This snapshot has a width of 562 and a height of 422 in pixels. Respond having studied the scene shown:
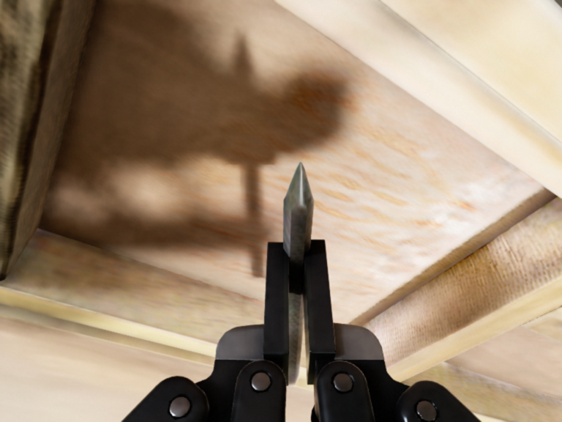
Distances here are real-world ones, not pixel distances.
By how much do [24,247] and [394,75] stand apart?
178 mm

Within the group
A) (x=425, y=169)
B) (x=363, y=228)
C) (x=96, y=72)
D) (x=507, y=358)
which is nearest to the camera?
(x=96, y=72)

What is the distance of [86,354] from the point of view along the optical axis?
206 millimetres

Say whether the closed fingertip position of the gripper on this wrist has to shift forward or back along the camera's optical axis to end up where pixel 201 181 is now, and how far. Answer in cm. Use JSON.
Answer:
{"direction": "forward", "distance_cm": 4.4}

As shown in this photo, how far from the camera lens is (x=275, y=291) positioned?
4.29 inches

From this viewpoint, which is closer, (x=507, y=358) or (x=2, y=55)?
(x=2, y=55)

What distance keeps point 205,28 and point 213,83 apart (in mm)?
19

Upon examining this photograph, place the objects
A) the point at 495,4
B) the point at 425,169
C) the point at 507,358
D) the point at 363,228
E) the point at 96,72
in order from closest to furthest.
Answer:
the point at 495,4
the point at 96,72
the point at 425,169
the point at 363,228
the point at 507,358

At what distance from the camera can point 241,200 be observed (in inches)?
7.18

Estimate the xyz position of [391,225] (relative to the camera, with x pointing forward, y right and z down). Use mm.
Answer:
(195, 56, 7)

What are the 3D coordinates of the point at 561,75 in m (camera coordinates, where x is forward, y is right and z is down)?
(0.098, 0.071, -0.034)

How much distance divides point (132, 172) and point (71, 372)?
5.27 inches

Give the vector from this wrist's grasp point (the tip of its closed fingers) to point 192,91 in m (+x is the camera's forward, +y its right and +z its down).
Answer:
(0.013, -0.037, -0.061)

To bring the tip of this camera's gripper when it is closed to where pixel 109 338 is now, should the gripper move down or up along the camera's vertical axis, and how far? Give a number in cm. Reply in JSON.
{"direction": "down", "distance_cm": 4.7}

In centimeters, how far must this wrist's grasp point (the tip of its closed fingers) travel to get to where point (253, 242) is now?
7.6

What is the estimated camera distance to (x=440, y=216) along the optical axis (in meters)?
0.191

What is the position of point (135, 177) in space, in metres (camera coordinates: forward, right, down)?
(0.172, -0.065, -0.015)

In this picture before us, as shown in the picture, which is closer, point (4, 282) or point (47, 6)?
point (47, 6)

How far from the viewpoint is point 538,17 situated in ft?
0.288

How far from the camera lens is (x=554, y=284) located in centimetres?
17.0

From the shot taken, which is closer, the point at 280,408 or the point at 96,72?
the point at 280,408

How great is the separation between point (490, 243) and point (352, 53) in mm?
152

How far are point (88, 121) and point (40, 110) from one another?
0.136 ft

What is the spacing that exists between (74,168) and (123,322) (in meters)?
0.078

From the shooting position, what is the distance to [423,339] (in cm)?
21.8

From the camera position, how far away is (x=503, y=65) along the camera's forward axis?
0.314 feet

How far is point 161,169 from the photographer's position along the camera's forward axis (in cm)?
16.9
